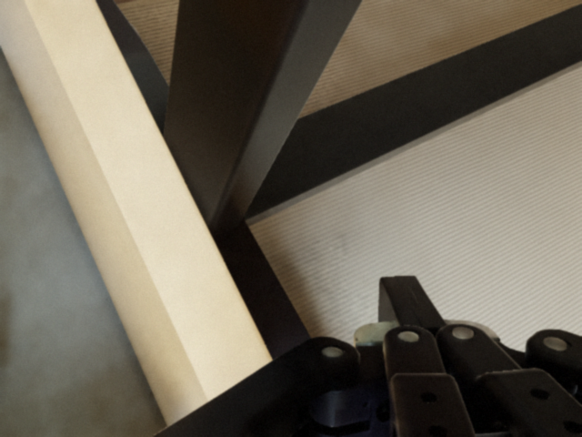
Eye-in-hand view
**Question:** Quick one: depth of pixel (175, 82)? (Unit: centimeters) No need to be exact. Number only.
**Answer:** 42

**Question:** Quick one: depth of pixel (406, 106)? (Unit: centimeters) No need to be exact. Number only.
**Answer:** 69

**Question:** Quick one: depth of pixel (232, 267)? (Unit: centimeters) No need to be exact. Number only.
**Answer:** 55

